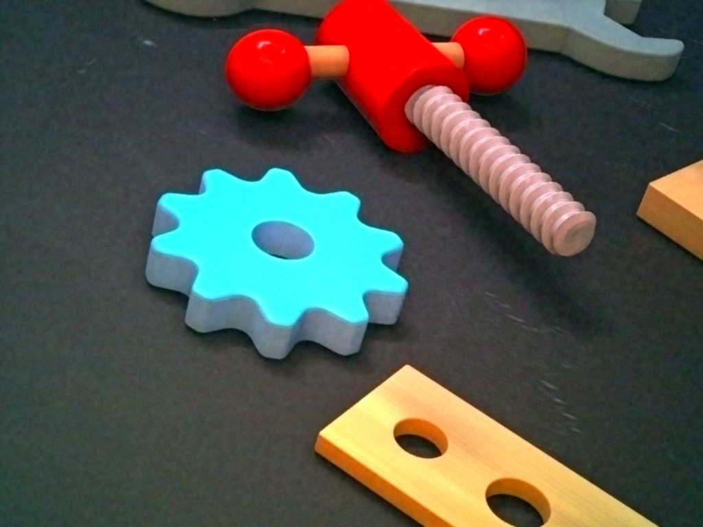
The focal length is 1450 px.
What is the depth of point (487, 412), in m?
0.286
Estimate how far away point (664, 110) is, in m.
0.410
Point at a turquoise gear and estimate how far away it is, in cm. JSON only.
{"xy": [317, 282], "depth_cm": 29.0}
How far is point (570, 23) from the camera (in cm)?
41.7
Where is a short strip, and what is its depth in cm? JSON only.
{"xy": [540, 481], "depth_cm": 26.5}
